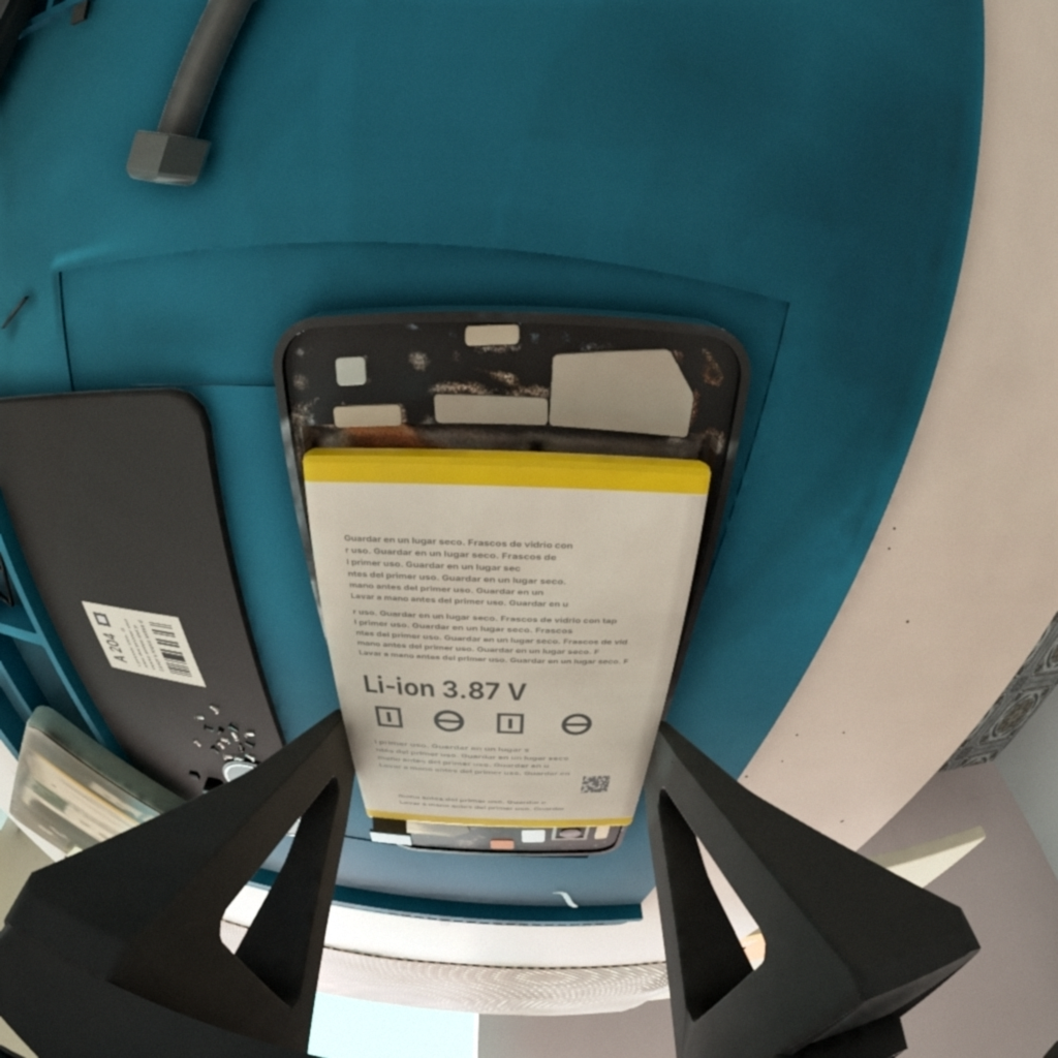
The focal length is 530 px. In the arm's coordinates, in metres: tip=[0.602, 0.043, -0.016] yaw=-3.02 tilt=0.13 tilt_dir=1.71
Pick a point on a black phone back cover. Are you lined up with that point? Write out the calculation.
Black phone back cover: at (145, 548)
Where the gripper would land: (501, 696)
Error right in the image ≈ -0.080 m
Error up in the image ≈ 0.038 m
Image right, in the arm's axes = (cos(yaw), sin(yaw)) = (cos(-3.02), sin(-3.02)) = (-0.993, -0.121)
Image up, in the arm's axes = (-sin(yaw), cos(yaw)) = (0.121, -0.993)
Move = error right * image right + error up * image up = -0.080 * (-0.993, -0.121) + 0.038 * (0.121, -0.993) = (0.084, -0.028) m
Goal = tip + move = (0.602, 0.043) + (0.084, -0.028) = (0.686, 0.015) m
Distance to move = sqrt(0.084^2 + (-0.028)^2) = 0.089 m
Lined up (within 0.02 m)? 0.089 >= 0.02, so no
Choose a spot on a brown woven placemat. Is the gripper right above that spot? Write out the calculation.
Brown woven placemat: at (472, 982)
Where the gripper would land: (501, 696)
Error right in the image ≈ -0.021 m
Error up in the image ≈ -0.378 m
Image right, in the arm's axes = (cos(yaw), sin(yaw)) = (cos(-3.02), sin(-3.02)) = (-0.993, -0.121)
Image up, in the arm's axes = (-sin(yaw), cos(yaw)) = (0.121, -0.993)
Move = error right * image right + error up * image up = -0.021 * (-0.993, -0.121) + (-0.378) * (0.121, -0.993) = (-0.025, 0.378) m
Goal = tip + move = (0.602, 0.043) + (-0.025, 0.378) = (0.577, 0.421) m
Distance to move = sqrt((-0.025)^2 + 0.378^2) = 0.379 m
Lined up (within 0.02 m)? 0.379 >= 0.02, so no
